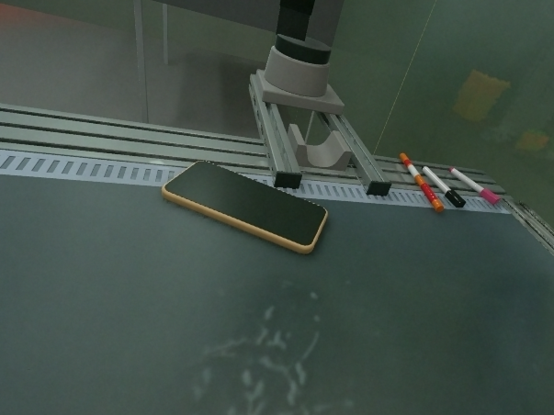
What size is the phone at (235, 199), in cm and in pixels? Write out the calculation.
Real size ≈ 15.4 cm
Opposite edges: (176, 176), (319, 233)
Size in the image = √((319 − 176)² + (233 − 176)²) = 154 px
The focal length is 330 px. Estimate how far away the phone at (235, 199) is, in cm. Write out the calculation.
Depth = focal length × real size / size in the image = 330 × 15.4 / 154 = 33.0 cm
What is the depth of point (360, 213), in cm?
38.6
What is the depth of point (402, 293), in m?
0.31
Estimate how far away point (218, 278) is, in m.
0.26
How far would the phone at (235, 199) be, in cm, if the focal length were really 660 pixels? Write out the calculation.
Depth = focal length × real size / size in the image = 660 × 15.4 / 154 = 66.0 cm
